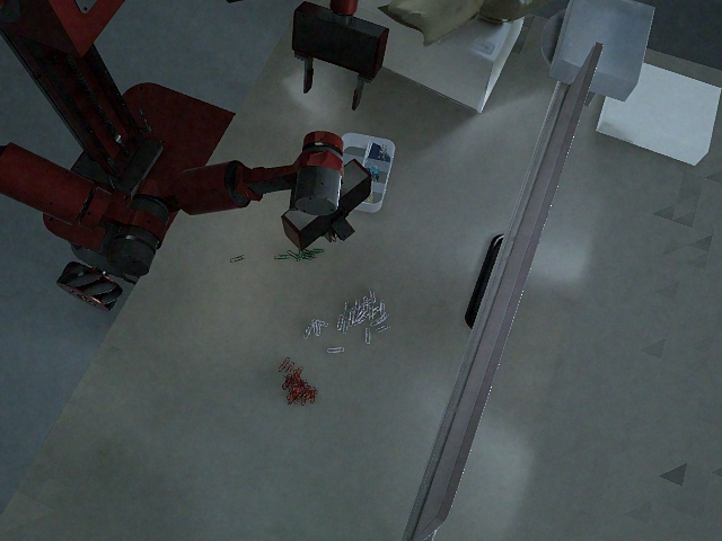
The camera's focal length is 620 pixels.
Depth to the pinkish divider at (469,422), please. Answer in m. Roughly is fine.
0.8 m
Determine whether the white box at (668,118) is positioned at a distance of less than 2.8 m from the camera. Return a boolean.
True
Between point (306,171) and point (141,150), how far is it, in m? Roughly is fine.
1.1 m
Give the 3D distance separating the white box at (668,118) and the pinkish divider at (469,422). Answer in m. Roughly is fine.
0.8 m
